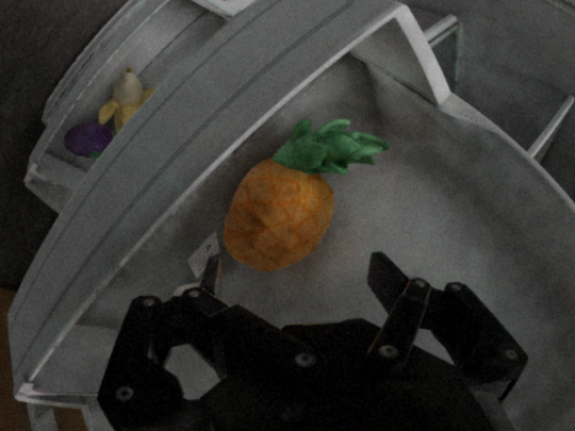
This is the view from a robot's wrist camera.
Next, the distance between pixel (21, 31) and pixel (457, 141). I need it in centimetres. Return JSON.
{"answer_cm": 106.9}
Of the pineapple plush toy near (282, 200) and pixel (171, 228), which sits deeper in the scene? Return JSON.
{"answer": "pixel (171, 228)"}
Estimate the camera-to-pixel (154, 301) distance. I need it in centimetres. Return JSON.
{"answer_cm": 10.2}
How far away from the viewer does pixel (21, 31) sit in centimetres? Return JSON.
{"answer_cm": 49.0}
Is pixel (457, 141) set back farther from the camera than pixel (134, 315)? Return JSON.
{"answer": true}
